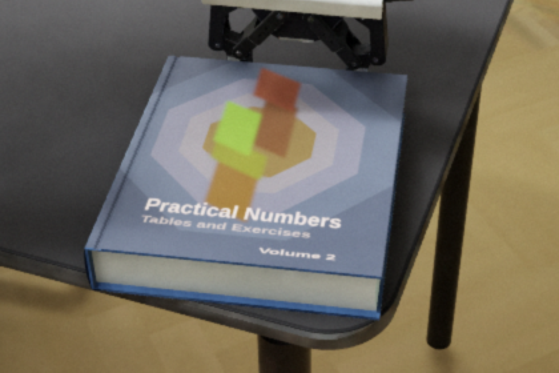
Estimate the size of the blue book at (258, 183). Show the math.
Actual size ~ 20.7 cm
Endpoints: (119, 169), (394, 198)
Size in pixels = sqrt((394 - 119)**2 + (198 - 169)**2) = 277 px
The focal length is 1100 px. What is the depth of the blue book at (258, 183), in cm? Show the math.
Depth = focal length * actual size / size in pixels = 1100 * 20.7 / 277 = 82.2 cm
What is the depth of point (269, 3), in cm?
79.0
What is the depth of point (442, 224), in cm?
153.7
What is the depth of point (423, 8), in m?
1.088
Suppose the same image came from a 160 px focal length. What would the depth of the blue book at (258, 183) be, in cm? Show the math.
Depth = focal length * actual size / size in pixels = 160 * 20.7 / 277 = 12.0 cm
